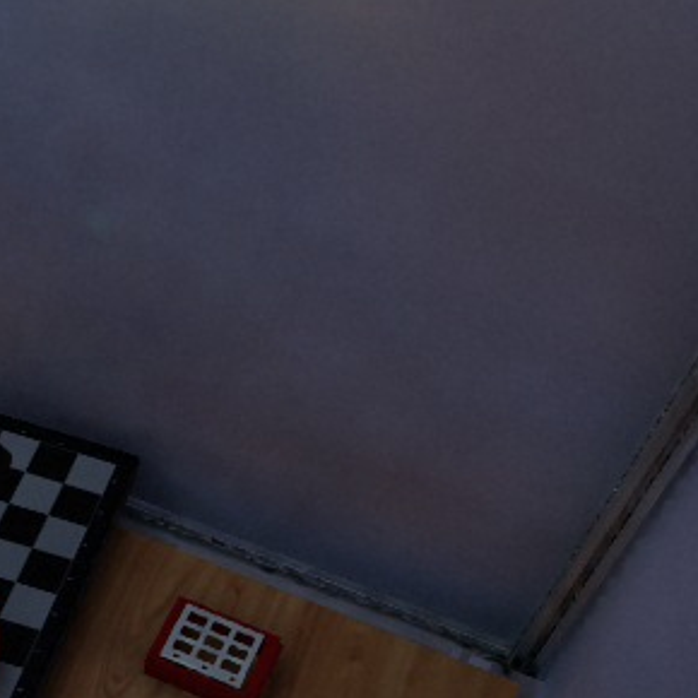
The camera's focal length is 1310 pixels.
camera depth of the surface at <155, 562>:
1.2 m
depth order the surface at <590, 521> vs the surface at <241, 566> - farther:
the surface at <241, 566>
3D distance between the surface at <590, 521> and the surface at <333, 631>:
0.3 m
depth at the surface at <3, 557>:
1.1 m
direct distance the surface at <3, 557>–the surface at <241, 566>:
0.2 m
